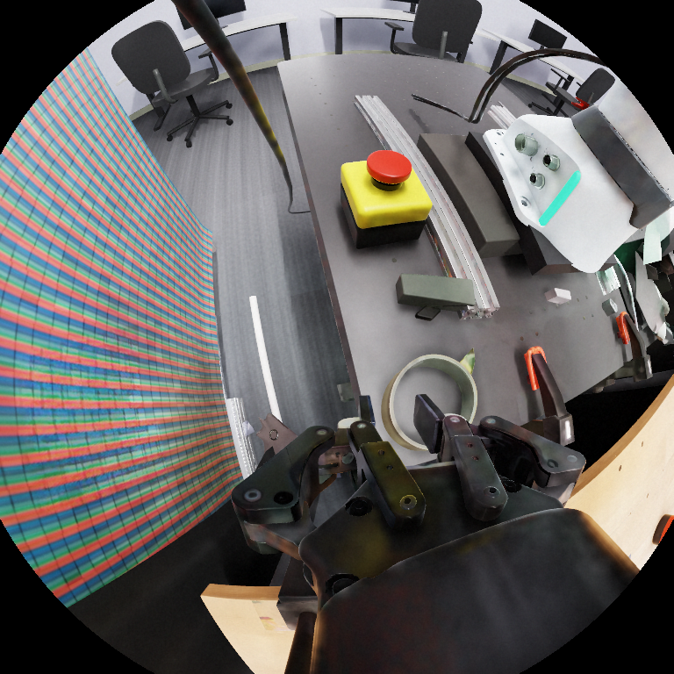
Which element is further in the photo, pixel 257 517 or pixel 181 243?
pixel 181 243

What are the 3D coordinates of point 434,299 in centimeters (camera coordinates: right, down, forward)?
(8.9, -3.4, 22.7)

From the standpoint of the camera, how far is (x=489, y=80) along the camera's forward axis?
12.7 cm

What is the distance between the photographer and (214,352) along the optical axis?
2.974 feet

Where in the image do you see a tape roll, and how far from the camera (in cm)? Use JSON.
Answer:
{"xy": [440, 363], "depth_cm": 22.3}

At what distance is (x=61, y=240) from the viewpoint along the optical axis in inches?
10.22

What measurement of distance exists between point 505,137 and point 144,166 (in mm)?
884

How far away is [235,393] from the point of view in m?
1.061

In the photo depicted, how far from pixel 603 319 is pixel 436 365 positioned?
0.991 ft

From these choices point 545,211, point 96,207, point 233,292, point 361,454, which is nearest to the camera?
point 361,454

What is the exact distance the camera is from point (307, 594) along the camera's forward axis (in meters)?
0.165

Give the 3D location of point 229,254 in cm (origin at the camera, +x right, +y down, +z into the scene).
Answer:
(-54.2, -41.8, 121.0)

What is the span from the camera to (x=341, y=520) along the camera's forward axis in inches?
2.55

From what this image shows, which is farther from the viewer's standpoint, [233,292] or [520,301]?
[233,292]

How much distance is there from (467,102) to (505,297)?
18.58 inches

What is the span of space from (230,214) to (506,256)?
4.614ft

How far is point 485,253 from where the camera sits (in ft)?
0.809

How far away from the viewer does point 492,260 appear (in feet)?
0.858
